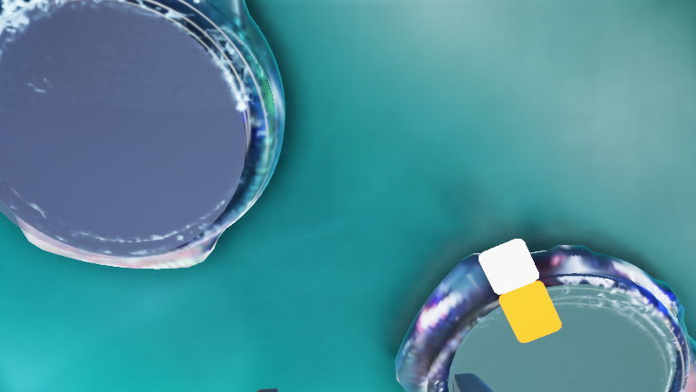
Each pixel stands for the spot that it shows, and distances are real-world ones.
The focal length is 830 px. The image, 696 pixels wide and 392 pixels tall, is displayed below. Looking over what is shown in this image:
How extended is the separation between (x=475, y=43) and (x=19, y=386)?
0.105m

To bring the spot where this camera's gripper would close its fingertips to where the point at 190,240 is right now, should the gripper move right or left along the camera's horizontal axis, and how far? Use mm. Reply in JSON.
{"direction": "left", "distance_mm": 27}

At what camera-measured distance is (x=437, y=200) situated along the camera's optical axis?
0.139 m

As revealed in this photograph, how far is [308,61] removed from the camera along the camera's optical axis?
0.127 metres

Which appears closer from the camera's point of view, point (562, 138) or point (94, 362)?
point (562, 138)

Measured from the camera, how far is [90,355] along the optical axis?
0.154m

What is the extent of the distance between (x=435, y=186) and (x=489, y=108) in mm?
16

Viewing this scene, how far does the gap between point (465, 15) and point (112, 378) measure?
3.67 inches

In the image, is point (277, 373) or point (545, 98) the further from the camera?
point (277, 373)

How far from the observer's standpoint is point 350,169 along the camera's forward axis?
0.136 m

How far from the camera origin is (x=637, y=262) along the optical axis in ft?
0.480

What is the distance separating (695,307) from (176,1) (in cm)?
10.6

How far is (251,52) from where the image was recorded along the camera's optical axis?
115mm

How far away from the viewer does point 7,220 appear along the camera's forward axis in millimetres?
139

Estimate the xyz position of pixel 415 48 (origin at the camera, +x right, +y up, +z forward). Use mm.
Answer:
(10, 23, 127)

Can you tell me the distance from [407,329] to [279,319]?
0.93 inches

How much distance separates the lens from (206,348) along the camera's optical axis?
0.504 feet

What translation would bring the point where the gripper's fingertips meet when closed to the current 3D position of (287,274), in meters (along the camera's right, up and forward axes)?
(-0.013, 0.017, 0.032)

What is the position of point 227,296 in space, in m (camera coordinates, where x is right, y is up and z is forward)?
(-0.021, -0.018, 0.148)

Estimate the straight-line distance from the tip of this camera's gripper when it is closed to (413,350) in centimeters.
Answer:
3.1

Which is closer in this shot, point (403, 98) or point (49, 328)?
point (403, 98)

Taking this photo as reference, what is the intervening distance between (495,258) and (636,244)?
3.1 centimetres

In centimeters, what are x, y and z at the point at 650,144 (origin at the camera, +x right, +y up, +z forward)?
(4.9, 0.8, 13.5)

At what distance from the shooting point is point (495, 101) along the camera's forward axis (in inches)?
5.16
